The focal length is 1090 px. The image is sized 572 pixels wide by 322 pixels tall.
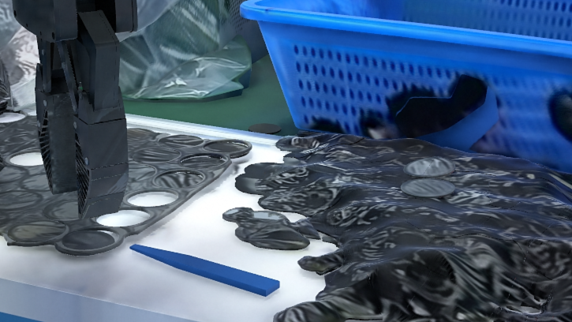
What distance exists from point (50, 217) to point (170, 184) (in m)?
0.103

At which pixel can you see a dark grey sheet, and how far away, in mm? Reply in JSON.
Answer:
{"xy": [12, 186], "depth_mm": 818}

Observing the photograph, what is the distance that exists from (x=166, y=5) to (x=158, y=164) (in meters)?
0.255

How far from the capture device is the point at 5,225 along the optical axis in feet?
2.454

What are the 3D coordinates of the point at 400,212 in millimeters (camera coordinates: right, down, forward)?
(78, 35, 738)

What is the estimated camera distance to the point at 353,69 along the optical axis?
913 millimetres

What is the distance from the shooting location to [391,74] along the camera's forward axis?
899mm

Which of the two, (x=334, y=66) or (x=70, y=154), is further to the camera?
(x=334, y=66)

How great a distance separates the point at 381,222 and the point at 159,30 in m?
0.415

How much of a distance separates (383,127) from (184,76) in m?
0.248

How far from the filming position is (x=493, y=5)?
1107mm

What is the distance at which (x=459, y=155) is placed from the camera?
86.2 centimetres

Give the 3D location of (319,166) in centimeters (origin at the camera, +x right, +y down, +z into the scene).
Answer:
(2.6, 0.4, 84.4)

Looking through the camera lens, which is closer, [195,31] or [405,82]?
[405,82]

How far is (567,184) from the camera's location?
0.825 metres

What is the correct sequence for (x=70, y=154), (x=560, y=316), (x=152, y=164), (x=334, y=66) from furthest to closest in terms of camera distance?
(x=334, y=66) > (x=152, y=164) > (x=70, y=154) > (x=560, y=316)

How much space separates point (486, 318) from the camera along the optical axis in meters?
0.624

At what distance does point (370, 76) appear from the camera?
90.9 cm
